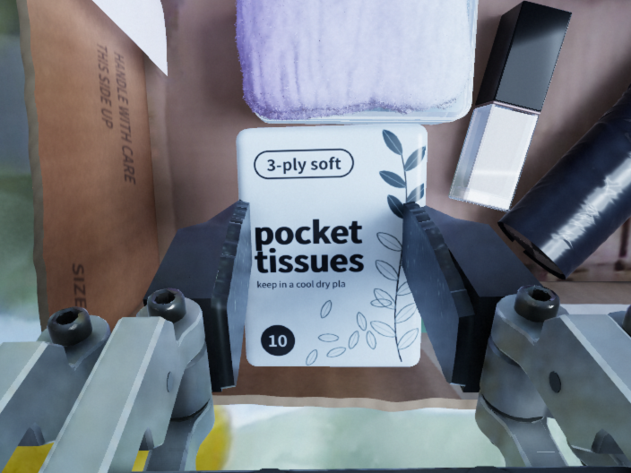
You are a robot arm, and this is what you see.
Pixel [78, 379] and the lip gloss at [507, 107]: distance, in inches? Answer: 7.5 in
Tell me how far it is between the fuzzy lavender cloth at [358, 14] and the white pocket tissue pack at [321, 267]. Answer in inches. Answer: 3.4 in
Give the depth of the fuzzy lavender cloth at [358, 14] relative to the camera. Answer in inches. Answer: 6.0 in
